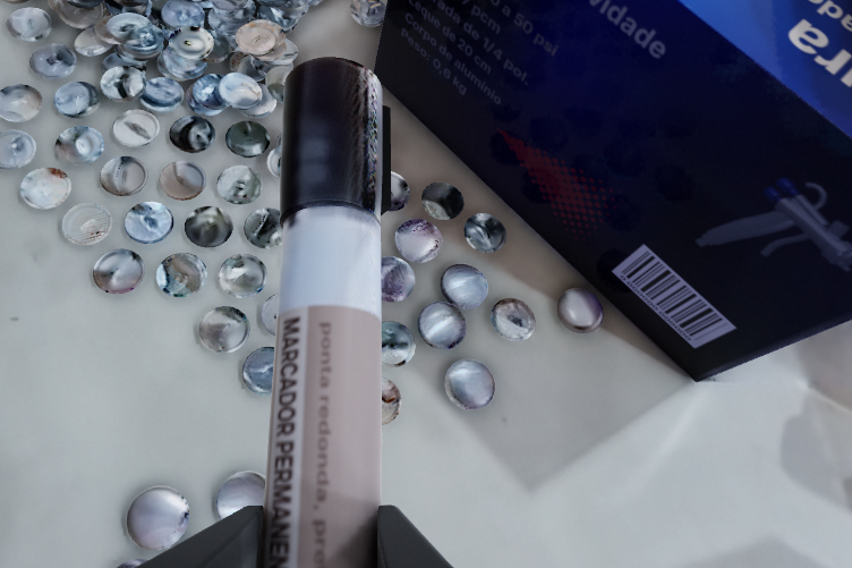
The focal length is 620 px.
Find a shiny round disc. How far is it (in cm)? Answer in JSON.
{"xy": [167, 508], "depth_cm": 22.4}
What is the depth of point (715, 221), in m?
0.219
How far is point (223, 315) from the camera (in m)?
0.258
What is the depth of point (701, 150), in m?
0.206
